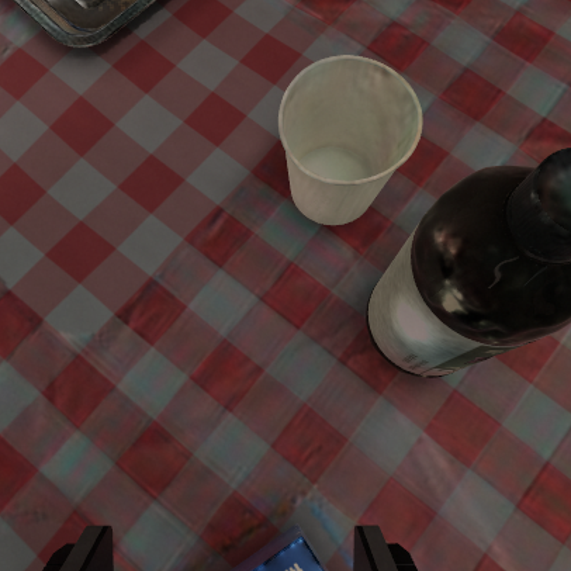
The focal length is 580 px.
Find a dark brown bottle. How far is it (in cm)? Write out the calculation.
Position in the image: (463, 251)
Edge pixels: (420, 222), (534, 341)
Apparent size = sqrt((534 - 420)^2 + (341 - 222)^2) = 165 px
True size: about 5.8 cm
Depth = focal length * true size / apparent size = 580 * 5.8 / 165 = 20.4 cm
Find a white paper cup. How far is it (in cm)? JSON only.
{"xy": [339, 155], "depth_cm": 37.3}
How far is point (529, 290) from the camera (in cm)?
18.8
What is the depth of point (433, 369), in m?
0.29
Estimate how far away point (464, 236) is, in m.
0.20
